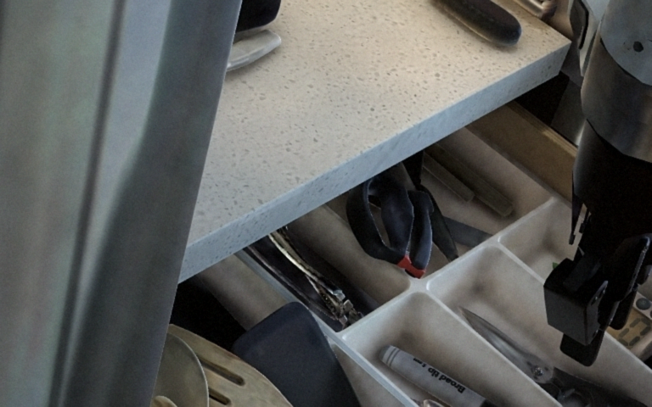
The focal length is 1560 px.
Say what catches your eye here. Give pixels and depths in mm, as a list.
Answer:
- black tools (399, 210): 1246 mm

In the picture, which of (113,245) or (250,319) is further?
(250,319)

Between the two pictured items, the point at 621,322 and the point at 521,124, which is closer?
the point at 621,322

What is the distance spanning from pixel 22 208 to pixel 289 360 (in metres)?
0.67

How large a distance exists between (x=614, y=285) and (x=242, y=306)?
1.313 ft

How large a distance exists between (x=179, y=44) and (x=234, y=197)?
600 millimetres

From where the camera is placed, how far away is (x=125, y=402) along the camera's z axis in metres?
0.60

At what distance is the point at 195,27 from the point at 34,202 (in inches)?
2.84

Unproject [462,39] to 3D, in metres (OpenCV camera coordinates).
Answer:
(0.111, -0.134, 1.270)

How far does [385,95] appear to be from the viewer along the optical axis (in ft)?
3.91

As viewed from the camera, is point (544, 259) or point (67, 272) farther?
point (544, 259)

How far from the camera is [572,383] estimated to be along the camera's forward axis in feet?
3.99

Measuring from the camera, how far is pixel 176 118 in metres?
0.50

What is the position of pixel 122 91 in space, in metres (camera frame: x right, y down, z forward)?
(-0.060, -0.033, 0.460)

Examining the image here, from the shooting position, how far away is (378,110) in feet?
3.86

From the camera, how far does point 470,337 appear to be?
1184 millimetres

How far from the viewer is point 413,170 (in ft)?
4.39

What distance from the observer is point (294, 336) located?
3.676 feet
